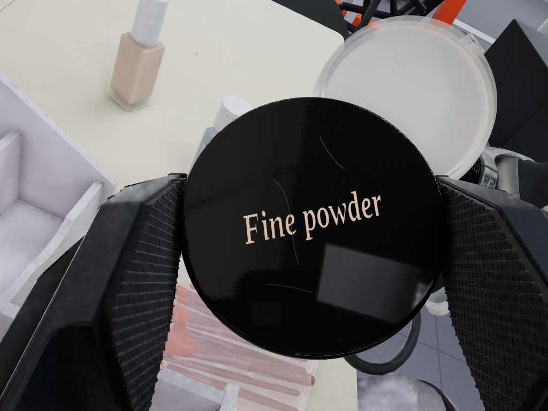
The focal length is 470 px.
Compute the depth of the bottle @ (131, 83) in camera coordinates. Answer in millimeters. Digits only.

419

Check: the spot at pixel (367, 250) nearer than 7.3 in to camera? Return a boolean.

True

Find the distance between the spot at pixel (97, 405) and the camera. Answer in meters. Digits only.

0.064

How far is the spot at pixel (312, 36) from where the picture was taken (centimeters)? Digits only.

72.0

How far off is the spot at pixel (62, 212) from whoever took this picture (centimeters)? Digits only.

32.4

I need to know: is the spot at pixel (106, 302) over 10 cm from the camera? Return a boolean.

False

